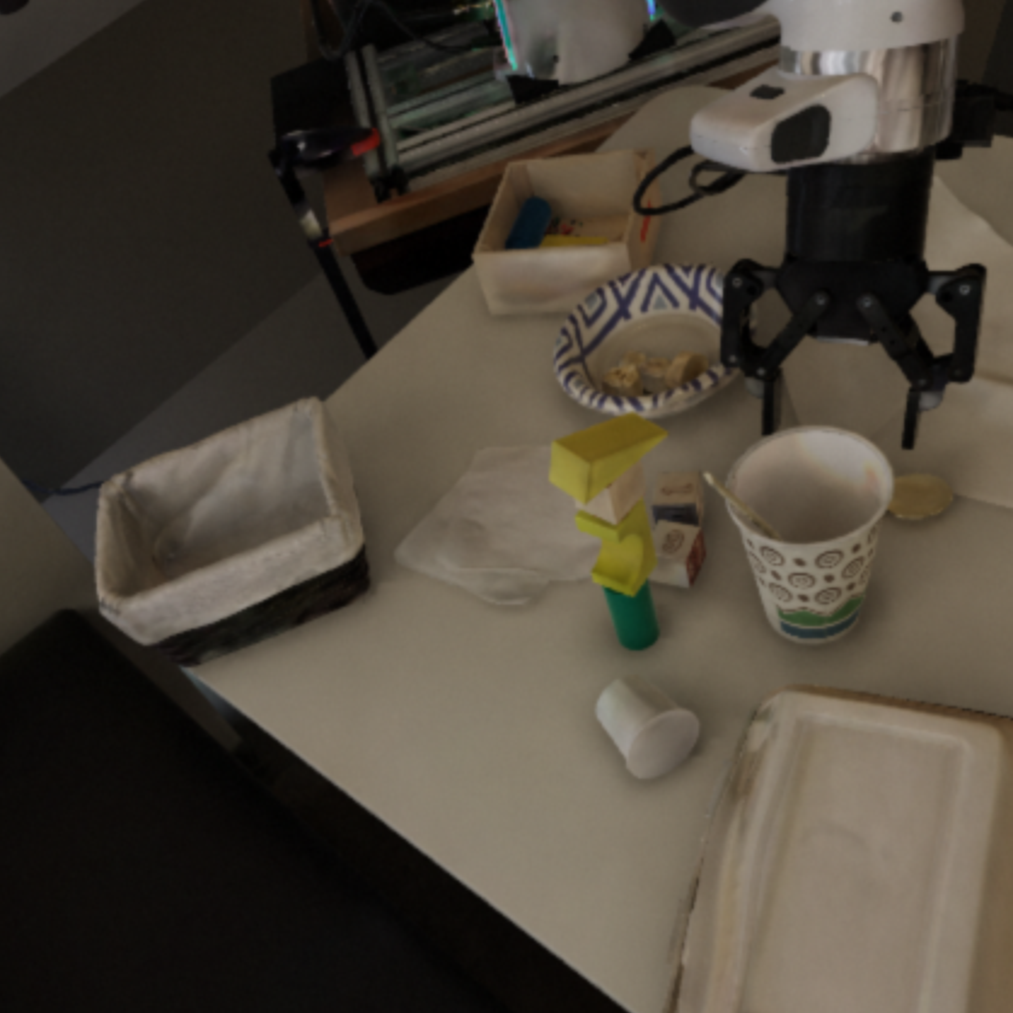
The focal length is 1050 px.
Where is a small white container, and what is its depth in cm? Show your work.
Pixel: (675, 731)
Edge pixels: (607, 688), (680, 761)
Size in pixels = √((680 - 607)² + (761 - 688)²) = 103 px
Actual size ≈ 6.1 cm
Distance from the camera = focal length × actual size / size in pixels = 1050 × 6.1 / 103 = 62.2 cm
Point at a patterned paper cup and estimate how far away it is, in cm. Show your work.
Pixel: (842, 494)
Edge pixels: (771, 625), (827, 425)
Size in pixels = √((827 - 771)² + (625 - 425)²) = 208 px
Actual size ≈ 12.7 cm
Distance from the camera = focal length × actual size / size in pixels = 1050 × 12.7 / 208 = 64.1 cm
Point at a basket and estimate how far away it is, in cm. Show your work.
Pixel: (206, 591)
Edge pixels: (96, 593), (355, 491)
Size in pixels = √((355 - 96)² + (593 - 491)²) = 278 px
Actual size ≈ 18.6 cm
Distance from the camera = focal length × actual size / size in pixels = 1050 × 18.6 / 278 = 70.3 cm
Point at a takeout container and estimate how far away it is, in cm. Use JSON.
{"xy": [842, 1009], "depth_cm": 45.5}
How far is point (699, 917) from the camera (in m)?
0.500
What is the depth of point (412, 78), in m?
1.206
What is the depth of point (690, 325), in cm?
82.3
